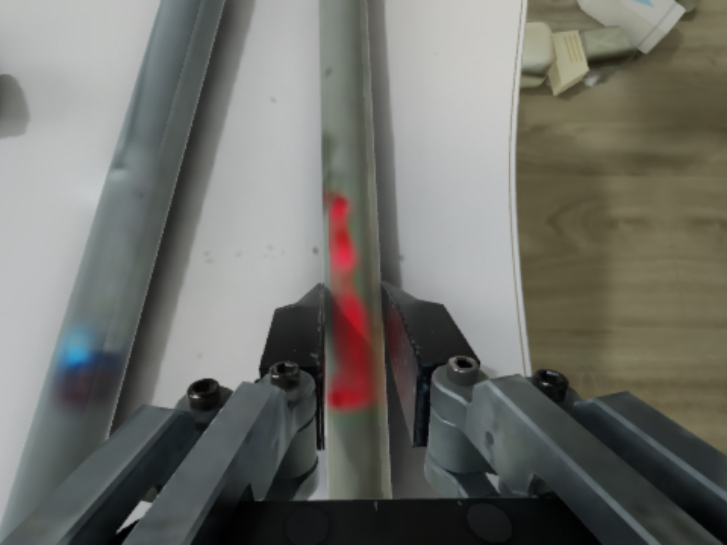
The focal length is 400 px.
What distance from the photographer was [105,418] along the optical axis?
0.383 ft

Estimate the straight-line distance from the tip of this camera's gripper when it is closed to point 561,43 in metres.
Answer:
0.46

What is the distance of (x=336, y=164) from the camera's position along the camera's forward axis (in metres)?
0.13

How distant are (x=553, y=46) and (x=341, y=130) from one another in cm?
40.8

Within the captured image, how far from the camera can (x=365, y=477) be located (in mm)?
110

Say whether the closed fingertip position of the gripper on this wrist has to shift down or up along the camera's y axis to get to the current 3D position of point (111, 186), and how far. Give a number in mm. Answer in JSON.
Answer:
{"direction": "up", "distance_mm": 34}

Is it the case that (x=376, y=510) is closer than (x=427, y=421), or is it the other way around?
(x=376, y=510)

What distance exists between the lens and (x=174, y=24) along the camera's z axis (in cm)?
13.6

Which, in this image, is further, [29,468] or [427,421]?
[29,468]

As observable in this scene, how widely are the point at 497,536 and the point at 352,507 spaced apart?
15 mm

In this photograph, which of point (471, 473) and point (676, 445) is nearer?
point (676, 445)

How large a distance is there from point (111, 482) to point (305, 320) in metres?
0.06

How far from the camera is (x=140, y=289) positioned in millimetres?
125

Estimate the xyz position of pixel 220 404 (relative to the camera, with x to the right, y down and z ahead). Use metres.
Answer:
(-0.023, 0.021, 0.062)

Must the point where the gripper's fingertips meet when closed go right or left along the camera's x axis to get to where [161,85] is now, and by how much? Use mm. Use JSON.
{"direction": "left", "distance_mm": 65}

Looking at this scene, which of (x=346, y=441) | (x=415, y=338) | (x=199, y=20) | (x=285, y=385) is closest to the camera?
(x=285, y=385)

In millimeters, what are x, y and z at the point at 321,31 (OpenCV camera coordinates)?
(-16, -88, 145)

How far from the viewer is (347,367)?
11.6 cm

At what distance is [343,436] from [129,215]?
9.5 cm

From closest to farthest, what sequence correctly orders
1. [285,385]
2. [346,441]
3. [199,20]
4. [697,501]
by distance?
[697,501]
[285,385]
[346,441]
[199,20]

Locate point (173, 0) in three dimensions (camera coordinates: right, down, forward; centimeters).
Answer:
(-6.9, -9.8, 13.8)

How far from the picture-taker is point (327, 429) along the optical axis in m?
0.12

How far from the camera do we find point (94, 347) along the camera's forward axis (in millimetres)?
114

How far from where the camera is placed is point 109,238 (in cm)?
11.9

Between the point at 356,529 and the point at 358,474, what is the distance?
0.237 feet

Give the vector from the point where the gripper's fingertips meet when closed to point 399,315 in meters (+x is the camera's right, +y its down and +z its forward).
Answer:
(0.013, 0.005, -0.040)
